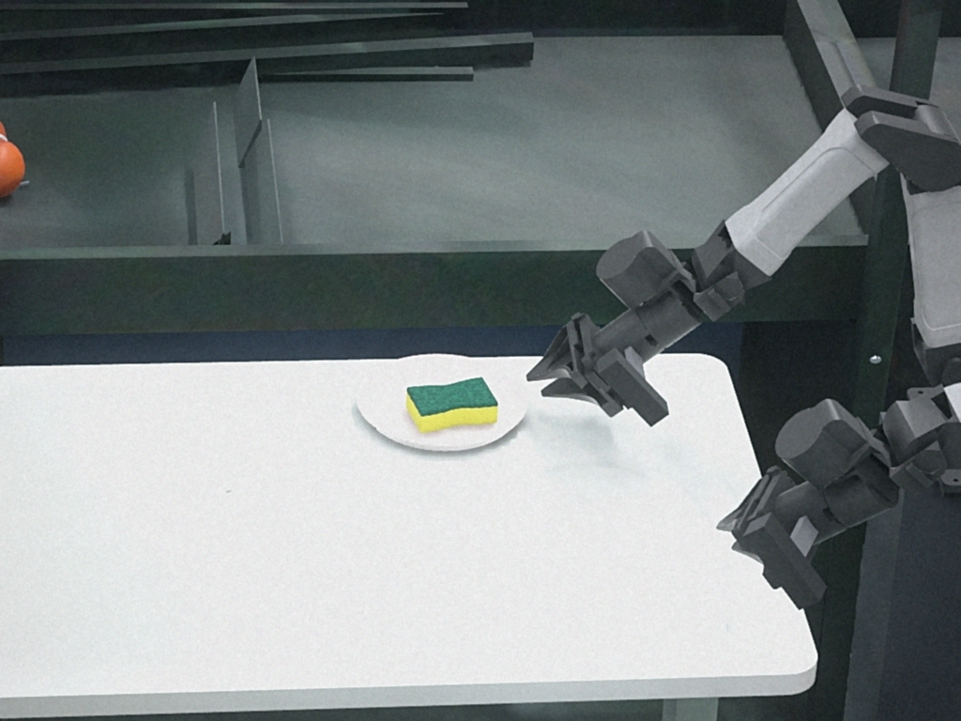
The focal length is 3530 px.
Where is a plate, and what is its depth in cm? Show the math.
Location: (393, 421)
Endpoints: (356, 402), (527, 402)
Apparent size = 527 − 356 = 171 px
Actual size ≈ 18.6 cm
Depth = focal length × actual size / apparent size = 3530 × 18.6 / 171 = 384.0 cm
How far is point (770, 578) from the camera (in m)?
3.318
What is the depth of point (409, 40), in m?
4.724
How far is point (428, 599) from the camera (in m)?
3.551
